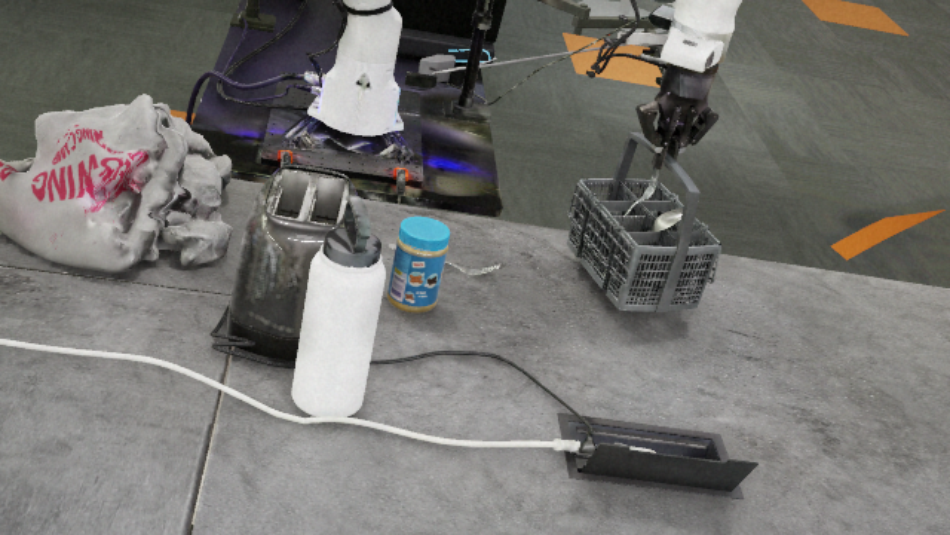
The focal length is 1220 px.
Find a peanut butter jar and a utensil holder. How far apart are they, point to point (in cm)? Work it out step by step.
Peanut butter jar: pixel (422, 296), depth ≈ 177.2 cm
Utensil holder: pixel (609, 237), depth ≈ 186.8 cm
Gap in the image plane ≈ 29.5 cm
Depth gap = 186.8 − 177.2 = 9.6 cm
Distance = √(gap in the image plane² + depth gap²) = √(29.5² + 9.6²) = 31.0 cm
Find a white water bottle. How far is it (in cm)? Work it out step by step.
Pixel: (333, 300)
Edges: (301, 327), (374, 340)
Size in the image = √((374 − 301)² + (340 − 327)²) = 74 px
Actual size ≈ 9.0 cm
Depth = focal length × actual size / size in the image = 1220 × 9.0 / 74 = 148.4 cm
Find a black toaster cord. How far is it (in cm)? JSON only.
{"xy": [588, 449], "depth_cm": 158.7}
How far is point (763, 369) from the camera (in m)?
1.846
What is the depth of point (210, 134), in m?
2.318
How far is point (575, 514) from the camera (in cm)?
145.8
